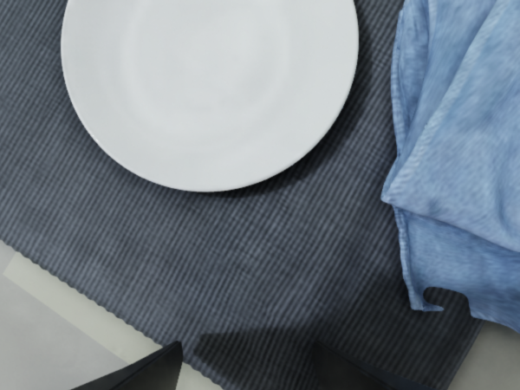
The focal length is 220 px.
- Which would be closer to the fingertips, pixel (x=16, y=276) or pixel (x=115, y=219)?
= pixel (x=115, y=219)
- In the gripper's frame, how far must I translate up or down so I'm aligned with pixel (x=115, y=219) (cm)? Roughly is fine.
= up: 5
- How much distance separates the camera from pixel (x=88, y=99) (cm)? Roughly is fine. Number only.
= 11
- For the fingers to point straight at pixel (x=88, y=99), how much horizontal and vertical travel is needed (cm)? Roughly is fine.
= left: 8 and up: 11
